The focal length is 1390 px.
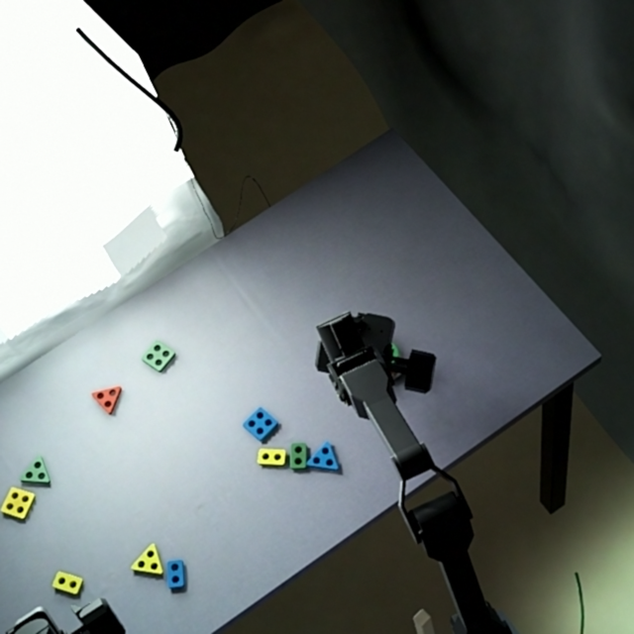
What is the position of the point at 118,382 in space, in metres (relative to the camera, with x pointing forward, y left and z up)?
(2.404, 0.344, -0.114)

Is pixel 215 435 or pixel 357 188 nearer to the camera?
pixel 215 435

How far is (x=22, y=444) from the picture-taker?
2374 mm

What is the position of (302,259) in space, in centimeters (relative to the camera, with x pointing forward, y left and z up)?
(246.9, 2.6, 10.3)

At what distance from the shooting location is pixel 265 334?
240.9 cm

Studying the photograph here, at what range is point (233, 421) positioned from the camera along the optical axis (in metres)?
2.34

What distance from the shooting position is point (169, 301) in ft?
8.09

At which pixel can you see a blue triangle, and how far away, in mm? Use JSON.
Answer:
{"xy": [325, 467], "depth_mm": 2271}

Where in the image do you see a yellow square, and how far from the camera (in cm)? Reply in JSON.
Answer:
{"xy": [16, 503], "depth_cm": 231.5}

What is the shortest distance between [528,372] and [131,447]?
679 mm

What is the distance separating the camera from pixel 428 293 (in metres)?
2.40

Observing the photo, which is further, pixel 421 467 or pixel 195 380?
pixel 195 380

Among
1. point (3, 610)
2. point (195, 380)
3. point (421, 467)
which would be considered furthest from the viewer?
point (195, 380)

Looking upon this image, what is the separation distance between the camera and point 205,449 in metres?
2.32

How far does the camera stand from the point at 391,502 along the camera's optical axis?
7.340ft

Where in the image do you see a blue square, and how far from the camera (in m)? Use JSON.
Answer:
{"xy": [258, 422], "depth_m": 2.324}

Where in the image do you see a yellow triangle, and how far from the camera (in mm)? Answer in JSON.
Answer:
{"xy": [145, 557], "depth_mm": 2241}

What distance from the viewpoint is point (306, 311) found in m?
2.42

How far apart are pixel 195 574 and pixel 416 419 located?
44.0cm

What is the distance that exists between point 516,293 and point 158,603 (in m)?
0.79

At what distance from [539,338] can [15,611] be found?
3.190 feet

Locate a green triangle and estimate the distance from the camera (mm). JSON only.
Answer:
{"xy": [24, 478], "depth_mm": 2334}
